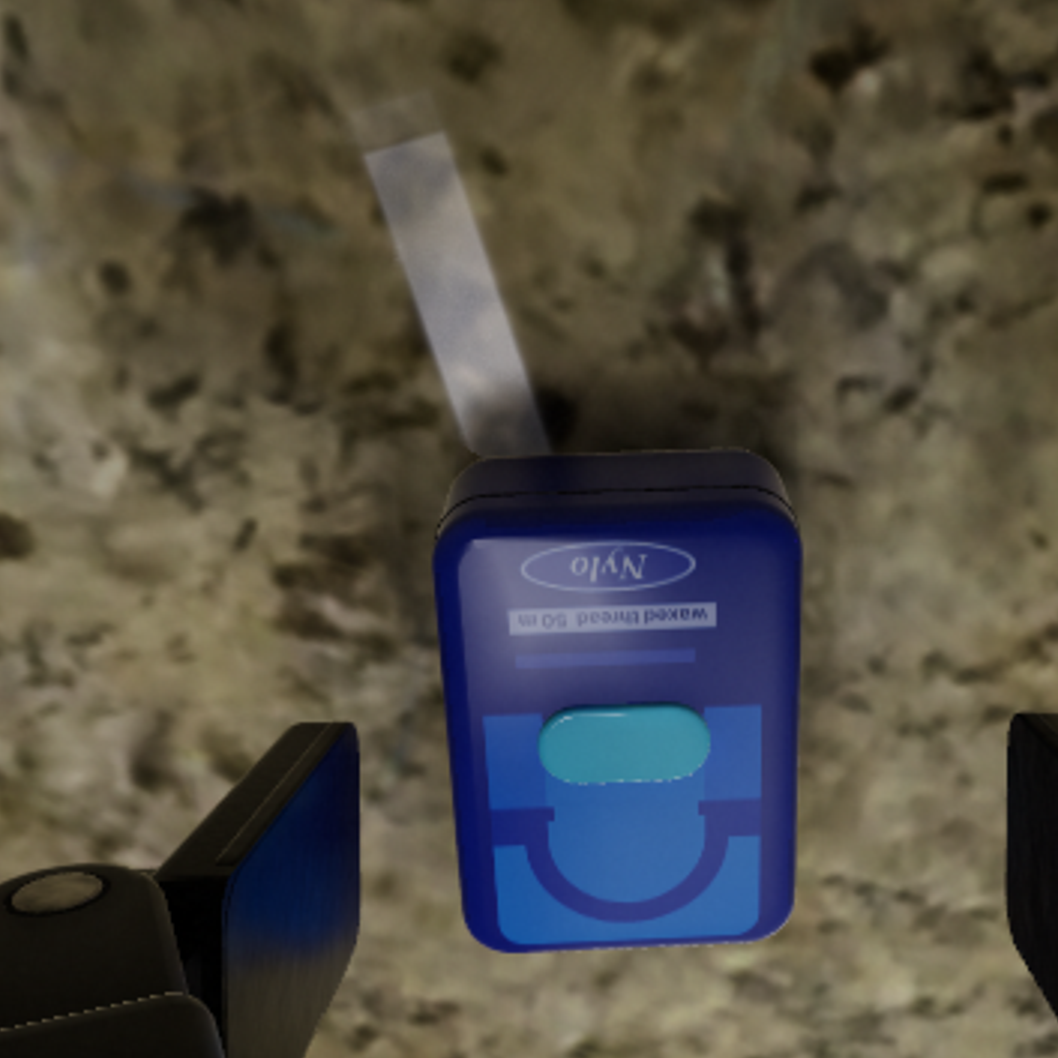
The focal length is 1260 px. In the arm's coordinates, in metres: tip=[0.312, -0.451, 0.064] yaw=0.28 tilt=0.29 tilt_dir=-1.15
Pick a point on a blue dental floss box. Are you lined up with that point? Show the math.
Blue dental floss box: at (642, 831)
Where the gripper would land: (676, 745)
Gap right in the picture ≈ -0.004 m
Gap up in the picture ≈ -0.012 m
Picture right, in the arm's axes = (cos(yaw), sin(yaw)) = (cos(0.28), sin(0.28)) = (0.961, 0.276)
Picture up, in the arm's axes = (-sin(yaw), cos(yaw)) = (-0.276, 0.961)
Move = gap right * picture right + gap up * picture up = -0.004 * (0.961, 0.276) + (-0.012) * (-0.276, 0.961) = (-0.001, -0.013) m
Goal = tip + move = (0.312, -0.451) + (-0.001, -0.013) = (0.311, -0.464) m
Distance to move = sqrt((-0.001)^2 + (-0.013)^2) = 0.013 m
Lined up (within 0.02 m)? 0.013 < 0.02, so yes
